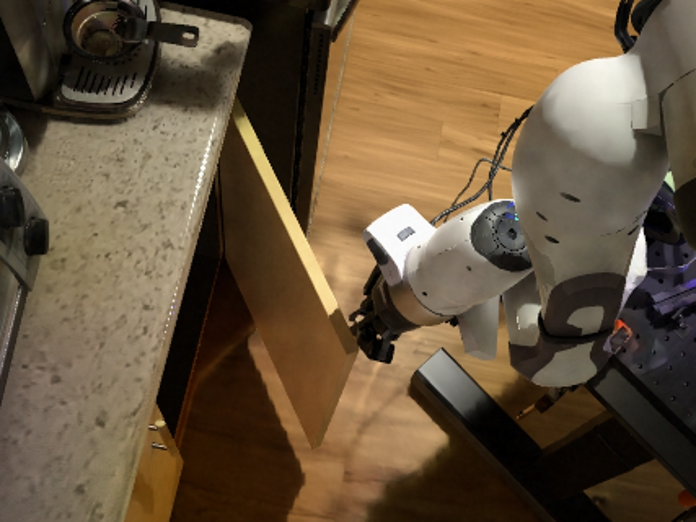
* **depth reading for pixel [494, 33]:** 7.0 feet
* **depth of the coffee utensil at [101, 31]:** 3.3 feet
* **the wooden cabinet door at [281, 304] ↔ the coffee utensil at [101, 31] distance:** 1.6 feet
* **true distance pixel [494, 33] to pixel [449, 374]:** 2.8 feet
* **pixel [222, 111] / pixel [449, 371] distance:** 2.9 feet
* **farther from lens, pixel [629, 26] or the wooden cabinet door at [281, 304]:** Pixel [629, 26]
